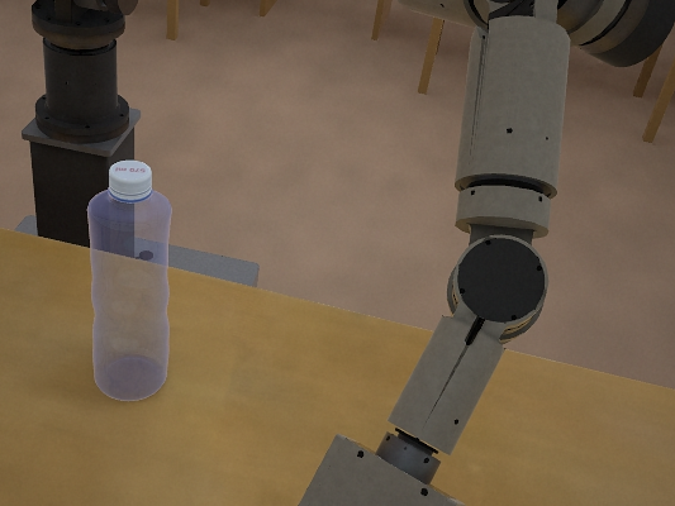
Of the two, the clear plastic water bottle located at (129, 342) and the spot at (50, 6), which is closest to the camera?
The clear plastic water bottle located at (129, 342).
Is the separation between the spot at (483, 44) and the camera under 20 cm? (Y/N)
N.
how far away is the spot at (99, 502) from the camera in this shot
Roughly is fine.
69 cm.
